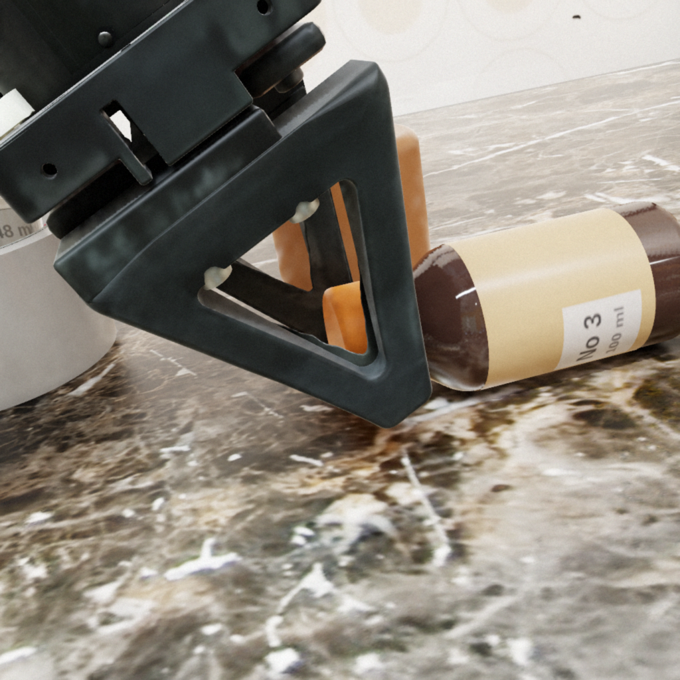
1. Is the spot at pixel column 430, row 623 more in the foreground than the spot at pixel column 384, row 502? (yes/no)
Yes
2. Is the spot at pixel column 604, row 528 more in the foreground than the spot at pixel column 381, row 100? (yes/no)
No
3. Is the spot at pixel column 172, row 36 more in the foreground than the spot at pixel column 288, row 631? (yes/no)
Yes
